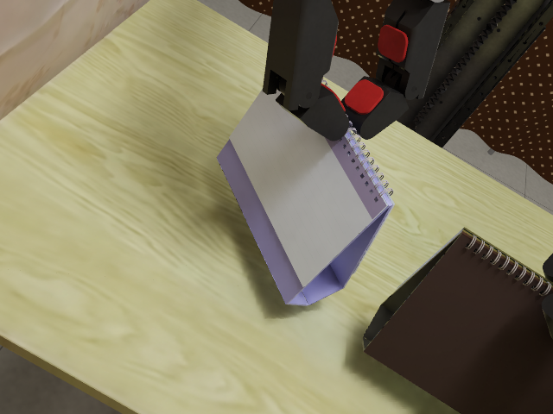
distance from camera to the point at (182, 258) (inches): 26.0
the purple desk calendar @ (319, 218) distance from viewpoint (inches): 22.6
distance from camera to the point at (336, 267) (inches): 25.7
